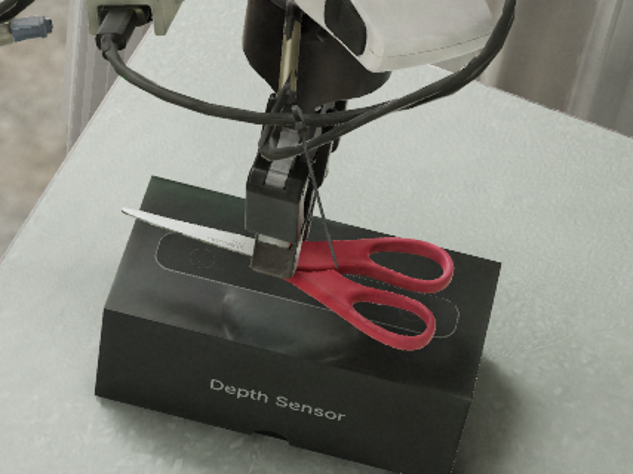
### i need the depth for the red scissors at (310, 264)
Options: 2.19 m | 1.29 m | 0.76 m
1.29 m

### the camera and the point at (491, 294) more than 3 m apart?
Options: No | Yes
No

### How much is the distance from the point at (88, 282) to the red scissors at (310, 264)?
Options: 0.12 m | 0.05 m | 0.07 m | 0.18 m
0.18 m

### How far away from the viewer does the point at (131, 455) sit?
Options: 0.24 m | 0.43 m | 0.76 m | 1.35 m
1.35 m

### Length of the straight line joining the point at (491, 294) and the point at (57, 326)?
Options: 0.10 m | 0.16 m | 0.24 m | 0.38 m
0.24 m

